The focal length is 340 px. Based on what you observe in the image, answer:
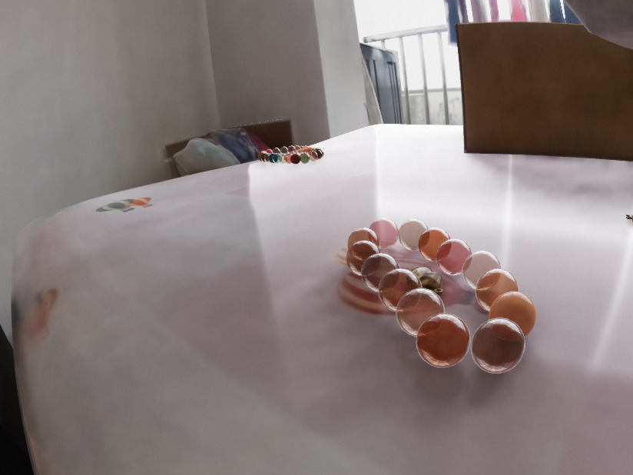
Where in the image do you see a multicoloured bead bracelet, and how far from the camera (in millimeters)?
[283, 157], 331 millimeters

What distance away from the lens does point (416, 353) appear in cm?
6.4

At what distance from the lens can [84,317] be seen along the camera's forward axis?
0.297 feet

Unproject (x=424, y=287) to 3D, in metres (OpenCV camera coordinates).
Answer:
(0.027, 0.013, 0.084)

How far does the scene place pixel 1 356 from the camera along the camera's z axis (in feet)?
0.51

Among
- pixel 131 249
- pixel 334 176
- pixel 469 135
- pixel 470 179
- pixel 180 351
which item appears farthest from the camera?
pixel 469 135

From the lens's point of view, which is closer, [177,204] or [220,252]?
[220,252]

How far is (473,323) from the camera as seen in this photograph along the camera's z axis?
0.07 m

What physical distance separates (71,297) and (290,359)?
9.2cm

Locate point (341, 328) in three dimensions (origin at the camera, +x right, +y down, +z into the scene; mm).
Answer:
(6, 21, 76)

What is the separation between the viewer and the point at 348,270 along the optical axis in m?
0.10

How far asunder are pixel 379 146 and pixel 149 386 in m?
0.37

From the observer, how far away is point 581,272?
79mm

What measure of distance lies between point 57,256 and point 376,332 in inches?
6.56

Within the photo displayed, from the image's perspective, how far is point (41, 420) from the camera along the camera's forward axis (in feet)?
0.18

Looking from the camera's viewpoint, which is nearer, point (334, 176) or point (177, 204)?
point (177, 204)

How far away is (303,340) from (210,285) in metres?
0.04

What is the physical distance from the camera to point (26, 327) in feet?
0.30
